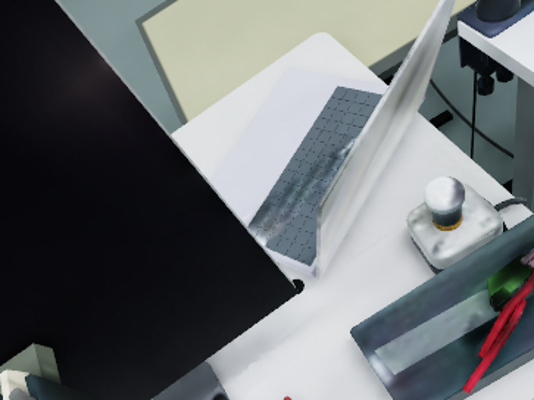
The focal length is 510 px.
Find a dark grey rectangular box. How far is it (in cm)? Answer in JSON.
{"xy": [433, 350], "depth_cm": 47.7}
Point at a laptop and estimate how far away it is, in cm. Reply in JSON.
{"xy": [309, 177], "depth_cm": 65.6}
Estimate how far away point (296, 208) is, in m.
0.639
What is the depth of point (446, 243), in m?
0.518
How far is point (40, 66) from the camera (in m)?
0.192
